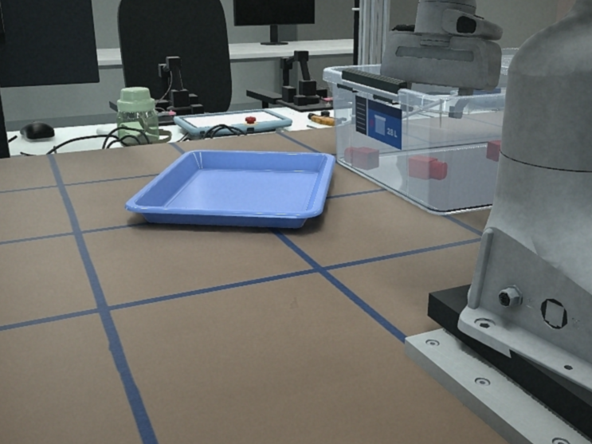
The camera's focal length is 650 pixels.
From the viewpoint of this shot, is the blue tray @ (260,188) under 200 cm away? Yes or no?
Answer:
Yes
Which is at less depth: the mouse @ (43,127) or the spot at pixel (43,76)?
Answer:
The spot at pixel (43,76), it seems.
Guess how far the spot at pixel (207,173) is from the lens. Roughly is fine.
Answer:
Depth: 113 cm.
Guess how far the spot at pixel (392,68) is from the lens. Roughly is fine.
Answer:
Around 107 cm.
